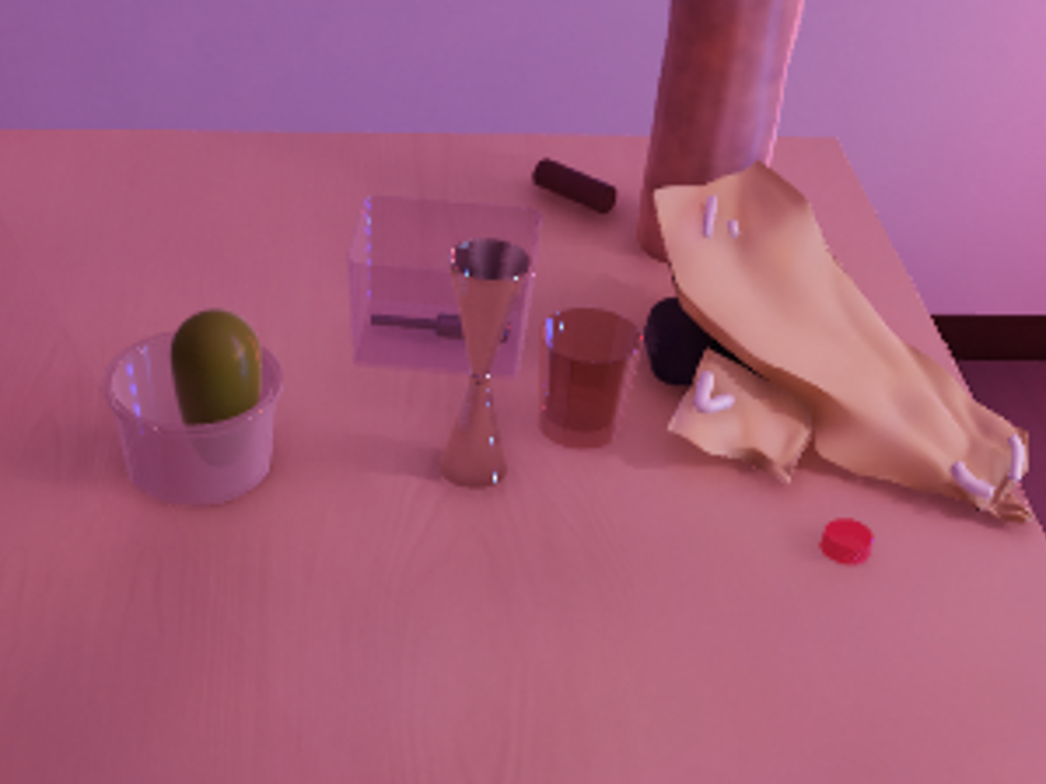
> Give your best guess for how wide the tumbler @ (578, 414) is. I need it in centimeters. Leave out the unit.
6.1
> Check the length of the tumbler @ (578, 414). I need it in centimeters. Leave out the unit.
9.5
> Tell me the distance from the viewpoint to the tall cylinder @ (750, 8). I need it in centimeters. Leave out the unit.
110.3
